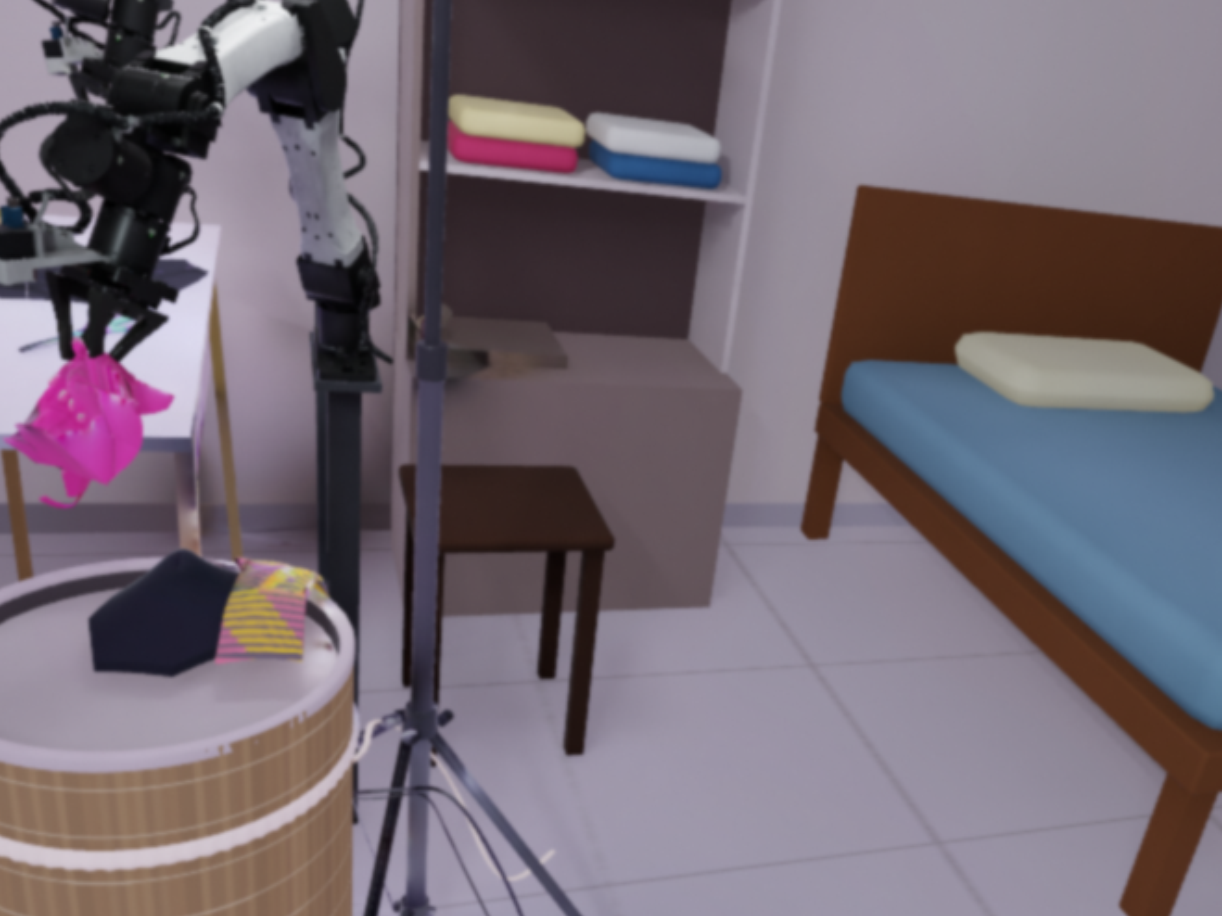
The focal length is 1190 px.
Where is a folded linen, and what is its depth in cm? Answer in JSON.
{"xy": [612, 132], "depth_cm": 231.6}
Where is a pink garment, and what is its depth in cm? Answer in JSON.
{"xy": [101, 392], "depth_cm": 106.9}
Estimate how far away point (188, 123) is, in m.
1.061
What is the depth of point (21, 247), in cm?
101.3
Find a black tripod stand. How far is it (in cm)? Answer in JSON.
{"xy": [427, 366], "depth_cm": 131.6}
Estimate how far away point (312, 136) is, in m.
1.338
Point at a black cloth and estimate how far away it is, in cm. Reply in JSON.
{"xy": [156, 629], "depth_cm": 120.1}
